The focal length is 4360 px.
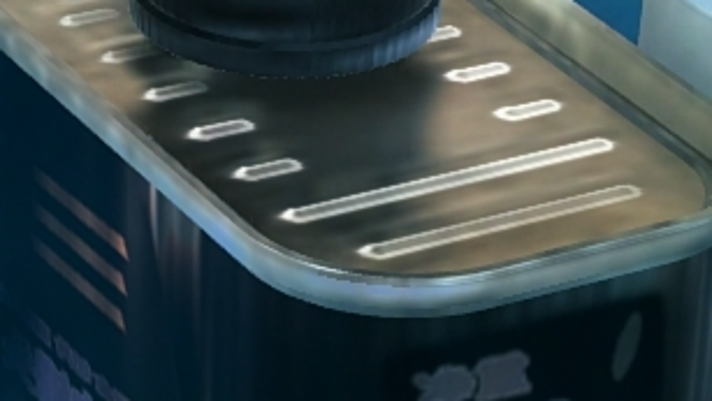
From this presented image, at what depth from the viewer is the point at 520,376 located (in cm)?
39.6

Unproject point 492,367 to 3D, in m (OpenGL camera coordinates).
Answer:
(0.012, -0.015, -0.394)

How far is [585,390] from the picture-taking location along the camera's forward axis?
0.40 metres

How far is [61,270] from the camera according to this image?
43.2 cm

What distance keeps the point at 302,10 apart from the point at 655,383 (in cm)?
5.0

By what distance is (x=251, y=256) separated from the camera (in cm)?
39.0

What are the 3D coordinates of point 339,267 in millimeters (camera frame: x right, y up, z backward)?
(-1, -6, -386)

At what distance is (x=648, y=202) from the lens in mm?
408

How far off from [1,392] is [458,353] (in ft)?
0.25

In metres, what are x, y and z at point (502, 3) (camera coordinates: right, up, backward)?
(0.015, 0.020, -0.446)

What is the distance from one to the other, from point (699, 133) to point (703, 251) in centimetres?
2.0

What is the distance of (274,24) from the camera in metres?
0.42

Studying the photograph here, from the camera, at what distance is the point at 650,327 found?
0.40 m

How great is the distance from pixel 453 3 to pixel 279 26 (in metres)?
0.03

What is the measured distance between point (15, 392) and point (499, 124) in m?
0.06

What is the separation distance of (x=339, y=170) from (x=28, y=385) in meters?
0.05

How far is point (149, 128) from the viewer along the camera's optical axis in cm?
41.8

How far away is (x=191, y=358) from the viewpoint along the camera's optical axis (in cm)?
41.0
